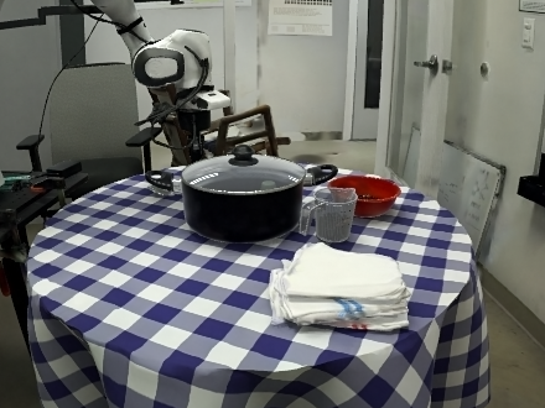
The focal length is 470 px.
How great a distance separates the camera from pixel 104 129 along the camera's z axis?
2158 mm

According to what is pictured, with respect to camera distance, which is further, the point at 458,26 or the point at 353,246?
the point at 458,26

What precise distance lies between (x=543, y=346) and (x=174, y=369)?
1.656 metres

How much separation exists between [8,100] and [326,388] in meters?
2.579

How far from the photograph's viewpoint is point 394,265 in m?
0.729

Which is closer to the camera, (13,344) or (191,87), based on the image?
(191,87)

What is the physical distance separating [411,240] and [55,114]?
185.6 centimetres

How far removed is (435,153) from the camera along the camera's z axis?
197.3cm

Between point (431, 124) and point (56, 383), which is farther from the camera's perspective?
point (431, 124)

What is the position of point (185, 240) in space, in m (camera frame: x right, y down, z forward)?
(-0.168, 0.070, 0.884)

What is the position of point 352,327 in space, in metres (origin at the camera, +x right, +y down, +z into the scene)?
(0.110, 0.170, 0.622)

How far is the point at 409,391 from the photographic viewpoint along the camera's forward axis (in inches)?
23.57

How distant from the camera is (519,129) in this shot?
5.741 ft

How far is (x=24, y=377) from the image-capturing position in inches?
57.02

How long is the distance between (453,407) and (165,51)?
0.979 metres

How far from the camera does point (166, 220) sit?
971 mm

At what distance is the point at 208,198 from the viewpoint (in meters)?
0.830
